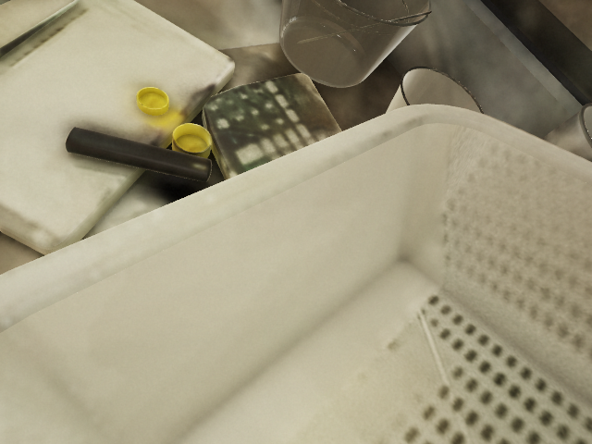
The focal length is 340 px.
1. Distance, the small yellow container at x=158, y=100 to pixel x=343, y=341?
270 millimeters
2. Which sits closer to the camera, the small yellow container at x=158, y=100 or pixel x=304, y=427, in this frame?
pixel x=304, y=427
3. dist pixel x=523, y=401 to pixel x=304, y=427?
165 millimeters
4. Taking 200 millimeters as the threshold, is pixel x=246, y=104 beyond it from the camera?
yes
5. Measure pixel x=266, y=326 to pixel x=178, y=230, straight line.
109 millimeters
6. What distance separates pixel x=266, y=326 from the camera?
236 millimeters
7. Quick one: depth of pixel x=178, y=230?
157 millimeters
